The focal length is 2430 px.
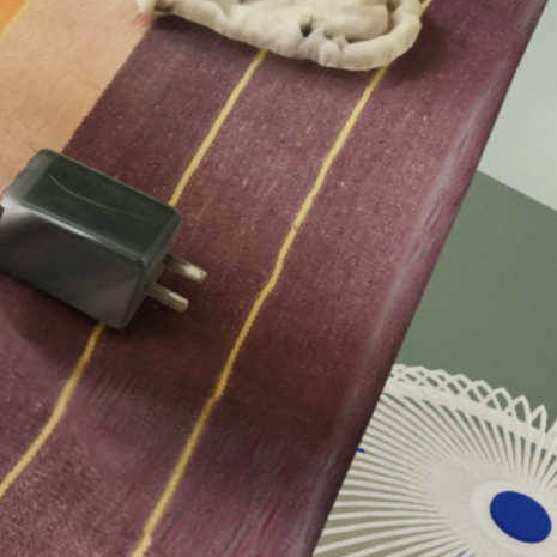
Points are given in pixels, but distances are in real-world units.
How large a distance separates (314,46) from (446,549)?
552mm

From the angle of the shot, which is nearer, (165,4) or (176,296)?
(176,296)

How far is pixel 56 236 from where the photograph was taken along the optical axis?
783 millimetres

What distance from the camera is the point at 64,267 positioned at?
788 millimetres

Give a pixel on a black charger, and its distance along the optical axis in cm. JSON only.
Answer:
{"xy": [89, 264], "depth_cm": 78.5}

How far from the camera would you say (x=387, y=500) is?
160.0cm

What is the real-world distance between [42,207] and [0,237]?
0.017 m

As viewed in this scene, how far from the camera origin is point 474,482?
149.9cm

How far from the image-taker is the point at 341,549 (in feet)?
5.074

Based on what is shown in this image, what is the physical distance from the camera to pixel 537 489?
1.518m

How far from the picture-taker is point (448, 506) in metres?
1.474

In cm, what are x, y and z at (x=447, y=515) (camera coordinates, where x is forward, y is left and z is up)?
(146.7, -10.2, -14.3)

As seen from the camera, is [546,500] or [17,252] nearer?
[17,252]

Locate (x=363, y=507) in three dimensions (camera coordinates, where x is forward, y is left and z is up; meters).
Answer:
(1.586, -0.055, -0.149)

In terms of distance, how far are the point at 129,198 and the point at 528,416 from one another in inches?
32.43

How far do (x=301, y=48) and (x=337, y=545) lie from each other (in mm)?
531

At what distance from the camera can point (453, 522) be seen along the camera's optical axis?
146.5 centimetres

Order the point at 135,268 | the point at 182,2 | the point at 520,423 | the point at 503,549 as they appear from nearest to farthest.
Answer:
the point at 135,268
the point at 182,2
the point at 503,549
the point at 520,423
